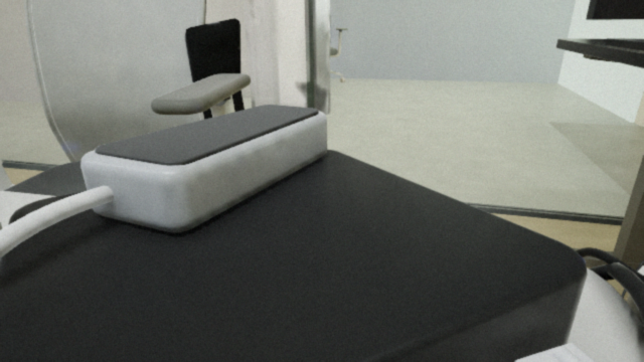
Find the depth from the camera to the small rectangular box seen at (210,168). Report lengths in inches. 4.3in
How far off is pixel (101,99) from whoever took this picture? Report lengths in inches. 42.1in
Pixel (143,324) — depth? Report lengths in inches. 3.0in
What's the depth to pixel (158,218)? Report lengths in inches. 4.1in
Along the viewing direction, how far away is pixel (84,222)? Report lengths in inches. 4.5in
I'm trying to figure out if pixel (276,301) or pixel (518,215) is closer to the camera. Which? Pixel (276,301)
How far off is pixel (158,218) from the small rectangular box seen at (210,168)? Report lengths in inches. 0.7in
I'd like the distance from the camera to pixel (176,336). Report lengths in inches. 2.9in
